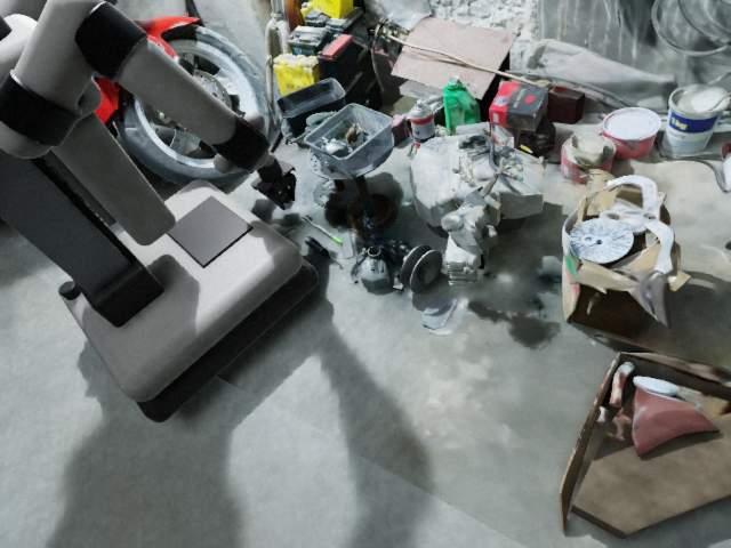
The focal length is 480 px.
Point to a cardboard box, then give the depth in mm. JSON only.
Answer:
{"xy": [635, 276], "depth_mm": 843}

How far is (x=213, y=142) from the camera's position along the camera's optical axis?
2.494 ft

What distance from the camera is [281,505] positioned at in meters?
0.94

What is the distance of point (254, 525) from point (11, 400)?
2.634 ft

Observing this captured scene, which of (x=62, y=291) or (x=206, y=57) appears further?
(x=206, y=57)

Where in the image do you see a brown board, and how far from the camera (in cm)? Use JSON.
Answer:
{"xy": [483, 41], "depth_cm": 139.0}

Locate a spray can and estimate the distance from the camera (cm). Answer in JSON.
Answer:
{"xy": [420, 123], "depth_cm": 128.9}

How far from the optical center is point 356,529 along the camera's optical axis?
87.9 cm

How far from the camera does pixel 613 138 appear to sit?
123.8 cm

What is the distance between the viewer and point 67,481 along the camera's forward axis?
42.35 inches

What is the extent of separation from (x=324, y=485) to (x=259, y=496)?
13.6cm

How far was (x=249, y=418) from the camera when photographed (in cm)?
106.6

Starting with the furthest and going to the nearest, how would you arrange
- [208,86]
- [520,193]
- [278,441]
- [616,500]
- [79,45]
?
[208,86], [520,193], [278,441], [616,500], [79,45]

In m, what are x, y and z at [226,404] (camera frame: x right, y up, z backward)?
(-0.319, -0.301, -1.101)

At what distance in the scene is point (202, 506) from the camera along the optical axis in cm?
97.0

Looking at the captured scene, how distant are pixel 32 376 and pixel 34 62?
97.3cm

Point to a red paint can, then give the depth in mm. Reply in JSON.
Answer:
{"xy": [636, 123], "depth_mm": 1254}

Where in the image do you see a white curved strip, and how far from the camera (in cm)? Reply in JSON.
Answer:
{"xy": [651, 194], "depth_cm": 90.3}

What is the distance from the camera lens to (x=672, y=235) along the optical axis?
32.62 inches

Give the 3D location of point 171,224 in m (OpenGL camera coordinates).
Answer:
(-0.404, 0.104, -1.001)

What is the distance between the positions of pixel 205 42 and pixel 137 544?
1.37 meters

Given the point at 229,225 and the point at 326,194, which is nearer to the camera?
the point at 229,225
